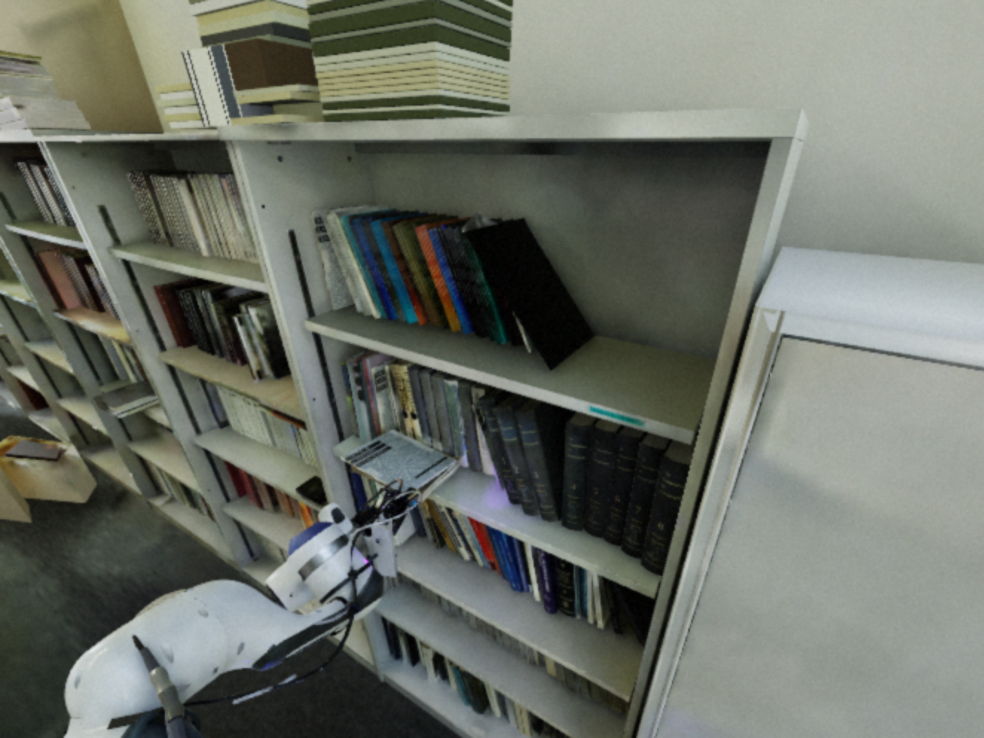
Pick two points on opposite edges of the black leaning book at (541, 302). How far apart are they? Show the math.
Physical size ≈ 32.3 cm
Edge pixels: (488, 218), (573, 352)
Size in pixels = √((573 − 488)² + (352 − 218)²) = 159 px
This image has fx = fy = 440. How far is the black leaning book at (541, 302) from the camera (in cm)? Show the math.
Distance = focal length × physical size ÷ size in pixels = 440 × 32.3 ÷ 159 = 89.4 cm
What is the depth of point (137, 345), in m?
1.66
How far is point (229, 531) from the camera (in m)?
2.17
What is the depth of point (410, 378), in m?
1.19
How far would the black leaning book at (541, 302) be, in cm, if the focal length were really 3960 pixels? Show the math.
Distance = focal length × physical size ÷ size in pixels = 3960 × 32.3 ÷ 159 = 804.5 cm
